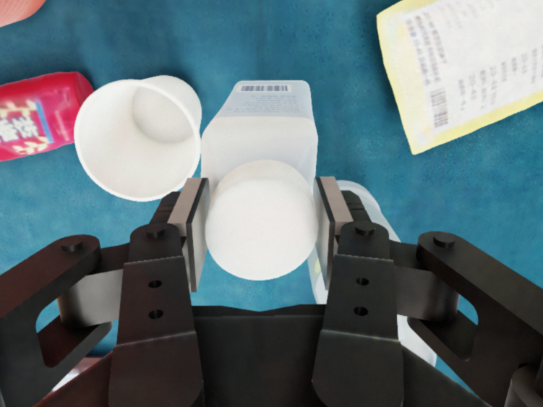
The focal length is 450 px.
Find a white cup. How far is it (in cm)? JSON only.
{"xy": [144, 149], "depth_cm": 32.3}
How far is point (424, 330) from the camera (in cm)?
11.1
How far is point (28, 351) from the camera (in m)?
0.090
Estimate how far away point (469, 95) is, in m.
0.296
